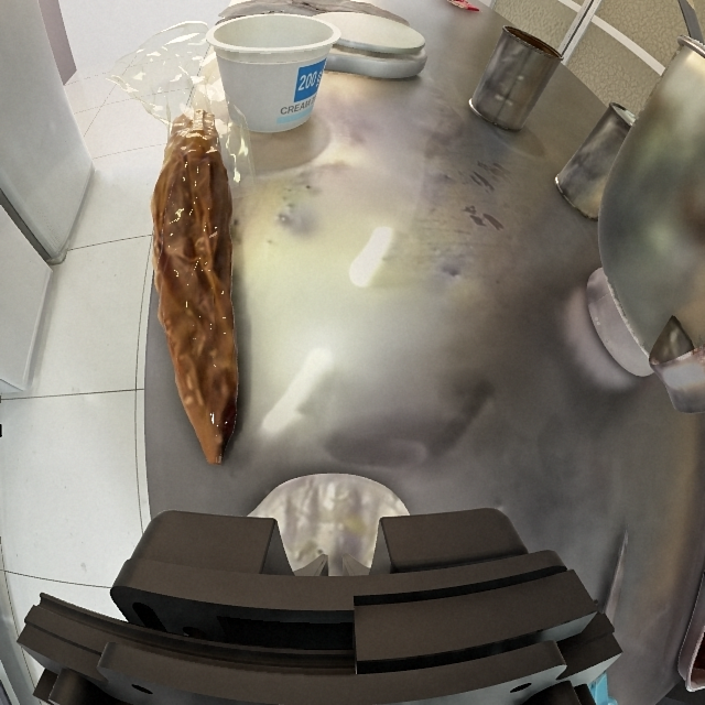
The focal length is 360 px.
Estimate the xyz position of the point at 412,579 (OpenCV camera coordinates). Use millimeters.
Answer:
(7, 26, 36)

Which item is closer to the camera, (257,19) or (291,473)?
(291,473)

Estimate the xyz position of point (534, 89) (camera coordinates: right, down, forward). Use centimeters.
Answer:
(18.0, -25.9, 25.9)

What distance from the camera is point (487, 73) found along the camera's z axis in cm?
27.3

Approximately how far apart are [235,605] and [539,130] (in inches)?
18.87

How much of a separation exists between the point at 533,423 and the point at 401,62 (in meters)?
0.371

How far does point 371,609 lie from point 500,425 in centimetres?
17.3

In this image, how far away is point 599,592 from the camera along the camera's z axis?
155 mm

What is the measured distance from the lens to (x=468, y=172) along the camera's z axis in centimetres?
26.6

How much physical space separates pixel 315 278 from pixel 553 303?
165 mm

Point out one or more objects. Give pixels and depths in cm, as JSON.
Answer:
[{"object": "empty white plastic tub", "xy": [271, 89], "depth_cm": 20.2}, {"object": "open tin can", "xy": [513, 74], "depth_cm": 25.0}]

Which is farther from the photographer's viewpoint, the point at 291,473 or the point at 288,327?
the point at 288,327

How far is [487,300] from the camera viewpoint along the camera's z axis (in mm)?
217

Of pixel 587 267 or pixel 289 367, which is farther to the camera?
pixel 587 267

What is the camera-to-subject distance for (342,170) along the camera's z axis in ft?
0.787

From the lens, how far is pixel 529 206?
264mm

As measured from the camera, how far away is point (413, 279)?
213 millimetres

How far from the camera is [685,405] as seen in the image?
0.097 metres
